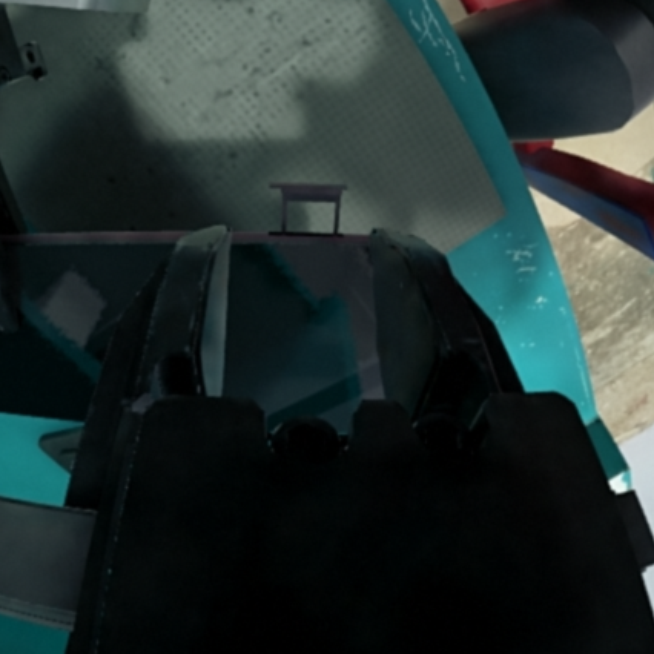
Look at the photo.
The red chair at (637, 204) and pixel (224, 122) are 37 centimetres apart.
Looking through the camera, the red chair at (637, 204) is about 36 centimetres away.
Of pixel (401, 62) and pixel (433, 184), the lower depth value goes to pixel (401, 62).
